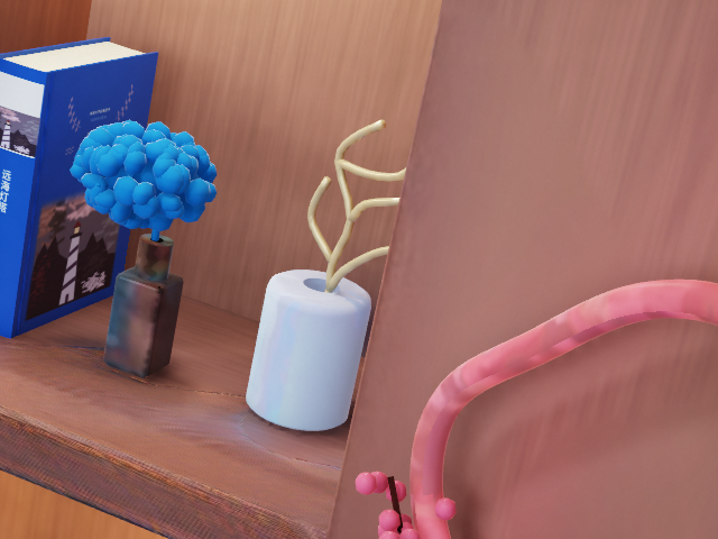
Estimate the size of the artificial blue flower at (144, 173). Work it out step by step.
True span ≈ 9.9 cm
Edge pixels: (80, 143), (205, 203)
Apparent span = √((205 - 80)² + (203 - 143)²) = 139 px
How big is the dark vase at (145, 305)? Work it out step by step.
True span ≈ 10.4 cm
Edge pixels: (134, 374), (156, 241)
Apparent span = √((156 - 134)² + (374 - 241)²) = 135 px
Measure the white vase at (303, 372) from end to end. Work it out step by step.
True span ≈ 12.0 cm
Edge pixels: (292, 428), (324, 271)
Apparent span = √((324 - 292)² + (428 - 271)²) = 160 px
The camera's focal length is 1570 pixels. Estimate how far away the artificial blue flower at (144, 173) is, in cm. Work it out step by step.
Depth = focal length · true span / apparent span = 1570 · 9.9 / 139 = 111.8 cm
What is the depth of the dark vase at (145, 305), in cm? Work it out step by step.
Depth = focal length · true span / apparent span = 1570 · 10.4 / 135 = 120.9 cm
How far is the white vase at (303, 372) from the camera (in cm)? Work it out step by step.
Depth = focal length · true span / apparent span = 1570 · 12.0 / 160 = 117.8 cm
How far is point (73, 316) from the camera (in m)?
1.280
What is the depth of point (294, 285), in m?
1.153
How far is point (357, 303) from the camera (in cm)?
114.8
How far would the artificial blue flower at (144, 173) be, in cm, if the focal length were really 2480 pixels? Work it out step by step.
Depth = focal length · true span / apparent span = 2480 · 9.9 / 139 = 176.6 cm
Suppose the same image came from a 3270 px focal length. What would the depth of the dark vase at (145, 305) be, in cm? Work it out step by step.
Depth = focal length · true span / apparent span = 3270 · 10.4 / 135 = 251.9 cm
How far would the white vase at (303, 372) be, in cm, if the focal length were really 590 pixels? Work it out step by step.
Depth = focal length · true span / apparent span = 590 · 12.0 / 160 = 44.2 cm
